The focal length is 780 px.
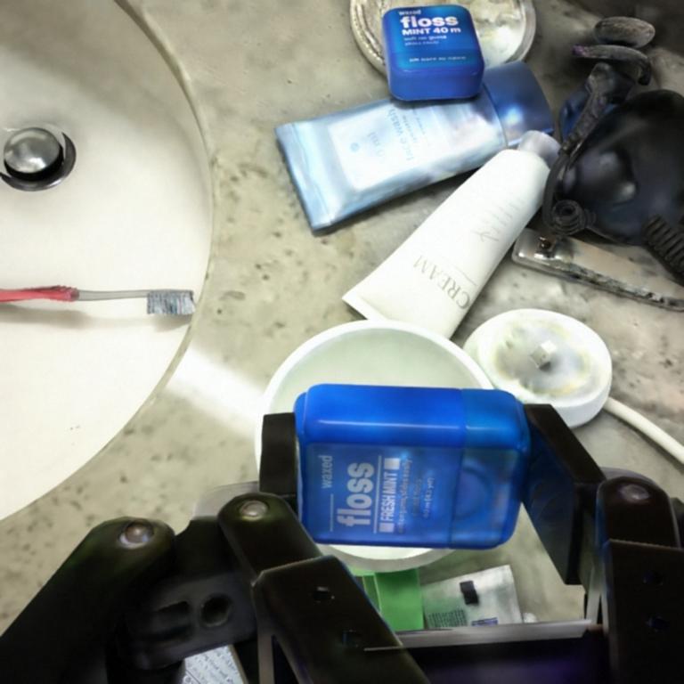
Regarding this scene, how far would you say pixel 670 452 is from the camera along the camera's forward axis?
317 millimetres

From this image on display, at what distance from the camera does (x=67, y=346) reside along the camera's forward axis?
461 mm

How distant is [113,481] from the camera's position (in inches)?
12.21

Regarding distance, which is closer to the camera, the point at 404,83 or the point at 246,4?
the point at 404,83

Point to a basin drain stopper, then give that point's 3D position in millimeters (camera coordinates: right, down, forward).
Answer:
(36,153), at (-202, -125, 518)

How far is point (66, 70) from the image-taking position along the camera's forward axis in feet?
1.735

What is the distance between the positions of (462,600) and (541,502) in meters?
0.157

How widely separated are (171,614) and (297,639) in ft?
0.124

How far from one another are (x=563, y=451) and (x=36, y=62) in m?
0.501

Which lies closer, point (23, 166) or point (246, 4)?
point (246, 4)

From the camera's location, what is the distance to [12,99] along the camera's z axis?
533mm

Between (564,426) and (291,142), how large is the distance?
23.4 cm

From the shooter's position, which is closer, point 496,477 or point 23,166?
point 496,477

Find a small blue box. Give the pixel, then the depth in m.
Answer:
(446, 50), 0.343 m

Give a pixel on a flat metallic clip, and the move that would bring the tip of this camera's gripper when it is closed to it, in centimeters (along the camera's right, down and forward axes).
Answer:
(574, 256), offset (8.6, -6.0, 15.9)

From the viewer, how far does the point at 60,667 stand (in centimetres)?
9.5

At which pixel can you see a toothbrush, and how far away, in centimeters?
(157,305), 43.0 centimeters

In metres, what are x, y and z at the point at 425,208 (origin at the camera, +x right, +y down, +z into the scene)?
(0.038, -0.061, 0.358)

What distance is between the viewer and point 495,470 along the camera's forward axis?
0.166m

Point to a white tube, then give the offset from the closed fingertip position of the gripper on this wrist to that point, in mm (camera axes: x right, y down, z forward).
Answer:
(411, 288), offset (14, -45, 147)

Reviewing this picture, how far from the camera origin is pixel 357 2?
38.4cm

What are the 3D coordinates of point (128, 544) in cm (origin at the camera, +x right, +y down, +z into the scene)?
(-3.2, 3.1, 11.8)
